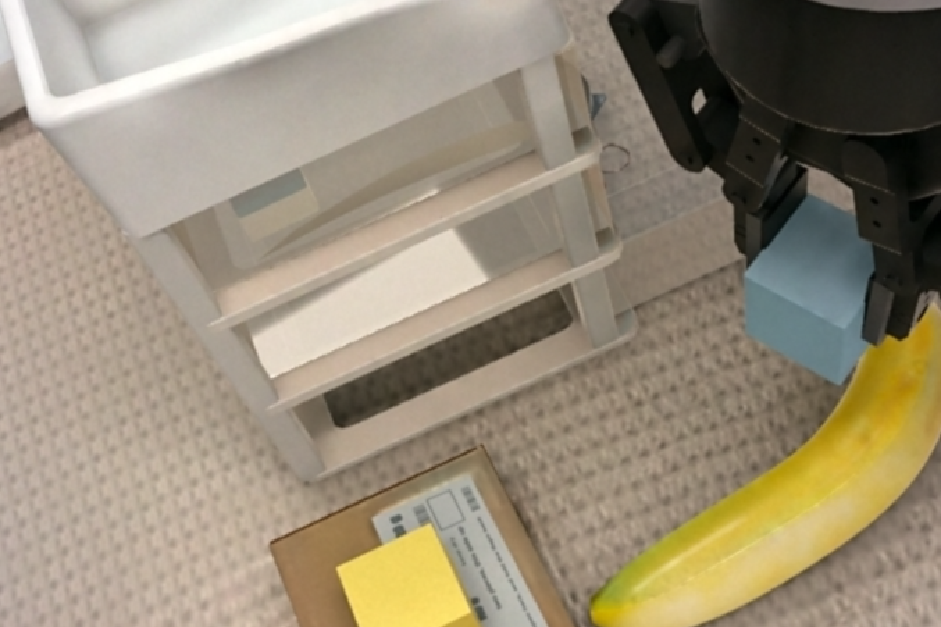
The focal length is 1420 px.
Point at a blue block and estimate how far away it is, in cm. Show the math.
Position in the image: (815, 302)
Opposite edges: (760, 252), (864, 310)
Apparent size = sqrt((864 - 760)^2 + (310 - 252)^2) = 119 px
Physical size ≈ 3.4 cm
Depth = focal length * physical size / apparent size = 1420 * 3.4 / 119 = 40.6 cm
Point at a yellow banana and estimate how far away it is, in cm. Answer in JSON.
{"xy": [869, 455], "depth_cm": 51.4}
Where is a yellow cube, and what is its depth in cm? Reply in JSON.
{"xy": [399, 622], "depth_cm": 45.4}
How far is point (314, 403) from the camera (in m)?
0.610
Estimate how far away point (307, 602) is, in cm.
50.2
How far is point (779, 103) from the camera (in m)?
0.303
